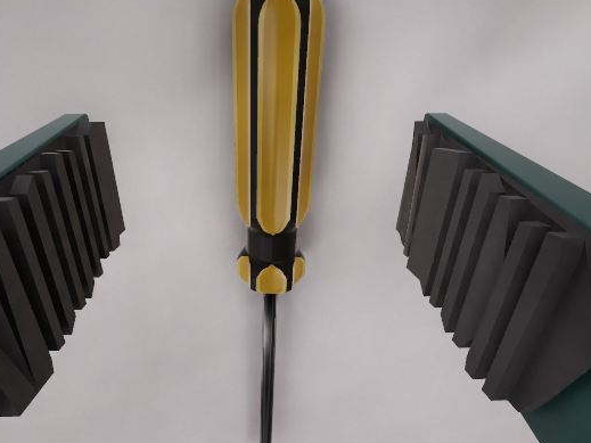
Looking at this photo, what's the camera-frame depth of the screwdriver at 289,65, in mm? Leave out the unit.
85
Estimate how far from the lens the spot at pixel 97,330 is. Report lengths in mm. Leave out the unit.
140
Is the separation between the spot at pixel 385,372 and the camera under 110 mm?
No.
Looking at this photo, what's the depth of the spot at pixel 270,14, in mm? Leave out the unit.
80
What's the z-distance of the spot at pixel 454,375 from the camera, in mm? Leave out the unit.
166
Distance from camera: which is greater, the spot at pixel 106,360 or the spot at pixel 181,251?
spot at pixel 106,360
